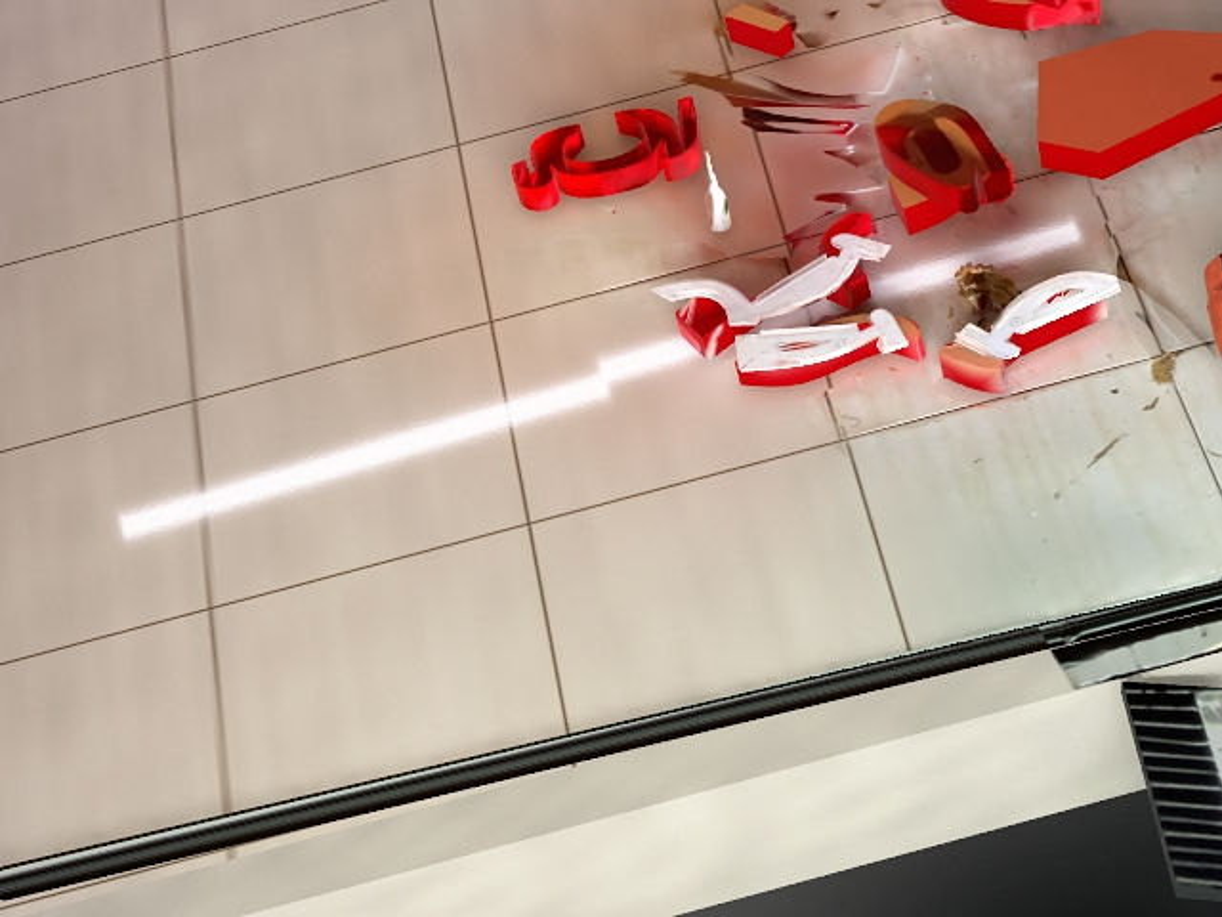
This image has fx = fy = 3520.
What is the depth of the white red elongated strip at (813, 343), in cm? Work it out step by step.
Physical size: about 21.0 cm
Opposite edges: (737, 358), (899, 327)
Apparent size = sqrt((899 - 737)^2 + (358 - 327)^2) = 165 px
Depth = focal length * physical size / apparent size = 3520 * 21.0 / 165 = 448.0 cm
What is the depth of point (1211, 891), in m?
3.794
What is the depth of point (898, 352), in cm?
450.3
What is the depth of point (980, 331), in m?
4.437
